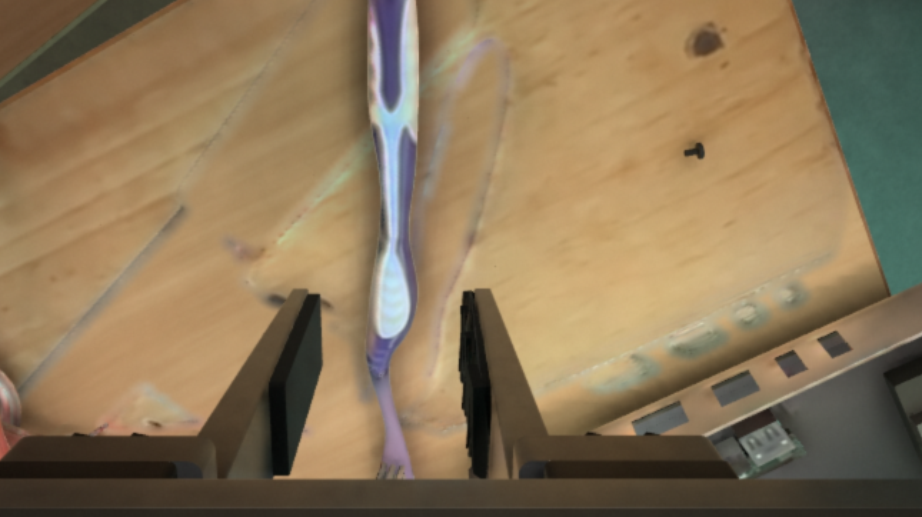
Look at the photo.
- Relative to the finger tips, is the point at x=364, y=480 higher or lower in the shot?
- In the shot, the point at x=364, y=480 appears lower than the finger tips.
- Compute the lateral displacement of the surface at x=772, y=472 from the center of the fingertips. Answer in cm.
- 12.1 cm to the right, approximately.
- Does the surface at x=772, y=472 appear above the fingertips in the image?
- No.
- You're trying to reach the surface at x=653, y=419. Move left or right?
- The answer is right.
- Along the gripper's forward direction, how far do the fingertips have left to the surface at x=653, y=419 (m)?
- Around 0.044 m to go.
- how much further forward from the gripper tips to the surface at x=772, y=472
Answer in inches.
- The surface at x=772, y=472 is 1.9 in ahead.
